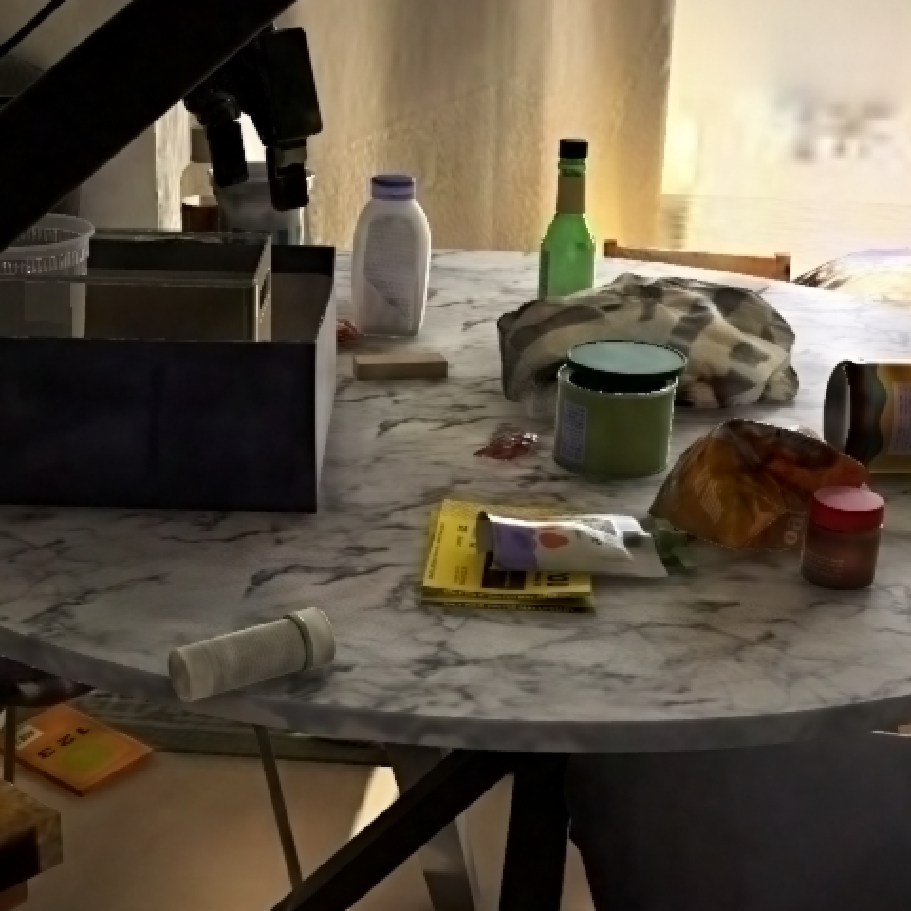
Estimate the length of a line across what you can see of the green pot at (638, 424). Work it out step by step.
True size ≈ 8.1 cm
Edge pixels: (556, 418), (669, 432)
Size in pixels = sqrt((669 - 556)^2 + (432 - 418)^2) = 114 px
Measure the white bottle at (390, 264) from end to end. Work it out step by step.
True size ≈ 11.7 cm
Edge pixels: (387, 335), (393, 201)
Size in pixels = sqrt((393 - 387)^2 + (335 - 201)^2) = 134 px
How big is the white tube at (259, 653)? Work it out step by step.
True size ≈ 7.8 cm
Edge pixels: (171, 680), (311, 638)
Size in pixels = sqrt((311 - 171)^2 + (680 - 638)^2) = 146 px
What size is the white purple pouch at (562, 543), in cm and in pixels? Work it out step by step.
True size ≈ 11.3 cm
Edge pixels: (476, 541), (656, 546)
Size in pixels = sqrt((656 - 476)^2 + (546 - 541)^2) = 180 px
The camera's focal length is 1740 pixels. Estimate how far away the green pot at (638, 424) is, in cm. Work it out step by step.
Distance from the camera = focal length * true size / size in pixels = 1740 * 8.1 / 114 = 123.6 cm
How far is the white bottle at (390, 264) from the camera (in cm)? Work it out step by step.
Distance from the camera = focal length * true size / size in pixels = 1740 * 11.7 / 134 = 151.9 cm
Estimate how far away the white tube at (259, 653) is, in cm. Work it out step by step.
Distance from the camera = focal length * true size / size in pixels = 1740 * 7.8 / 146 = 93.0 cm
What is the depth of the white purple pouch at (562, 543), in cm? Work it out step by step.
Distance from the camera = focal length * true size / size in pixels = 1740 * 11.3 / 180 = 109.2 cm
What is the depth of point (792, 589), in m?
1.067
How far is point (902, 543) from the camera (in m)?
1.137
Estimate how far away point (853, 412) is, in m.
1.217
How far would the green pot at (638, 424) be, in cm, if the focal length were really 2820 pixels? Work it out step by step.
Distance from the camera = focal length * true size / size in pixels = 2820 * 8.1 / 114 = 200.4 cm
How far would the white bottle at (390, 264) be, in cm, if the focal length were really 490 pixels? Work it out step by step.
Distance from the camera = focal length * true size / size in pixels = 490 * 11.7 / 134 = 42.8 cm
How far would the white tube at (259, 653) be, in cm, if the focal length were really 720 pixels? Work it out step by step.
Distance from the camera = focal length * true size / size in pixels = 720 * 7.8 / 146 = 38.5 cm
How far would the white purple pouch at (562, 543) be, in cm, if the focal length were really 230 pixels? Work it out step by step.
Distance from the camera = focal length * true size / size in pixels = 230 * 11.3 / 180 = 14.4 cm
